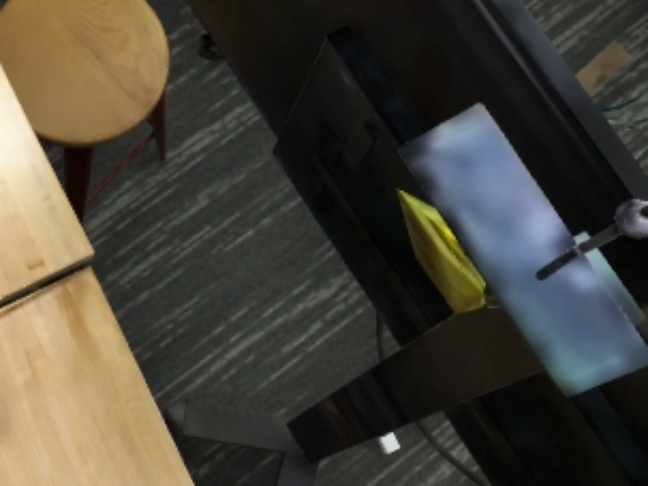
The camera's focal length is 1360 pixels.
Question: Estimate depth: the point at 54,3. (in meters) Round it. Return JSON.
Answer: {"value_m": 2.4}

Question: From the camera, how far is the stool at 75,35? (in meters) Round it. Return JSON.
Answer: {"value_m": 2.4}

Question: What's the camera depth reading for the point at 150,35? (in meters) Round it. Return JSON.
Answer: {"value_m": 2.4}

Question: From the camera, how far is the point at 88,95? (in meters) Round it. Return JSON.
Answer: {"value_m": 2.4}

Question: Find the real distance, not the image one, between the point at 159,110 and the point at 75,1. (in meters) Round it. Return JSON.
Answer: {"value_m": 0.3}

Question: How far into the scene is the point at 60,33, counting from the camera? (in meters) Round it. Return JSON.
Answer: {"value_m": 2.4}

